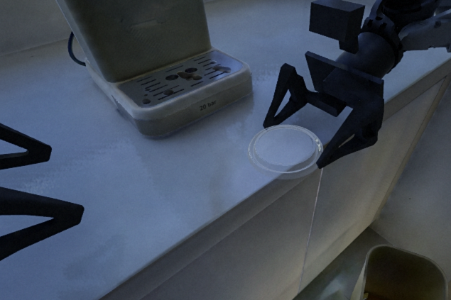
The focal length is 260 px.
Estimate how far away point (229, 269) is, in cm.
39.8
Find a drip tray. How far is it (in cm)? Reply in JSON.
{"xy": [234, 66], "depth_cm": 39.9}
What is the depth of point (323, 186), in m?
0.465
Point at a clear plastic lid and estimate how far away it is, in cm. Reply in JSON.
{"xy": [272, 147], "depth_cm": 29.5}
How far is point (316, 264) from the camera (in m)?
0.797
